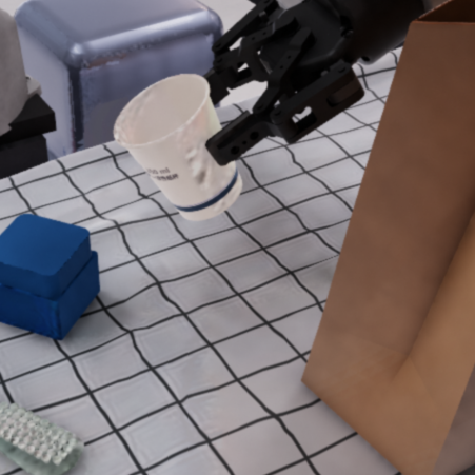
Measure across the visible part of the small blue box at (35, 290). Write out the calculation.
True span: about 8.3 cm
Opposite edges: (23, 329), (57, 221)
Span in the image = sqrt((57 - 23)^2 + (329 - 221)^2) = 113 px
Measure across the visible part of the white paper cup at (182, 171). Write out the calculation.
True span: about 10.5 cm
Opposite edges: (152, 85), (199, 221)
Span in the image = sqrt((199 - 152)^2 + (221 - 85)^2) = 144 px
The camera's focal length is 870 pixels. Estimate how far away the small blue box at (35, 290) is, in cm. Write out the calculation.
Depth = focal length * true span / span in the image = 870 * 8.3 / 113 = 63.9 cm
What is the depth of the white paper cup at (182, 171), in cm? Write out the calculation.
Depth = focal length * true span / span in the image = 870 * 10.5 / 144 = 63.4 cm
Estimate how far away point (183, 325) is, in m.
0.637
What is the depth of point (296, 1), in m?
1.006
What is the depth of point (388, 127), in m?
0.429
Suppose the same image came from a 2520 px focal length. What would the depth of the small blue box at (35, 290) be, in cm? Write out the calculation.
Depth = focal length * true span / span in the image = 2520 * 8.3 / 113 = 185.1 cm
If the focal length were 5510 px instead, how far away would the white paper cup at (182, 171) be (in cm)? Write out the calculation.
Depth = focal length * true span / span in the image = 5510 * 10.5 / 144 = 401.8 cm
